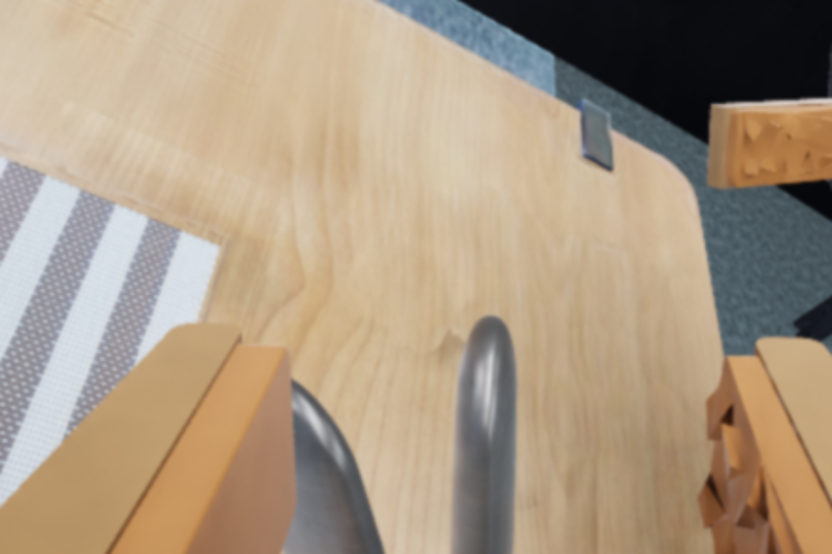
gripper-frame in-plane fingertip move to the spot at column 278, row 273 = 88 millimeters to the left, then 104 millimeters down
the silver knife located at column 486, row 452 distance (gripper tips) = 31 millimeters
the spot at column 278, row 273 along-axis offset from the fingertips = 277 millimeters
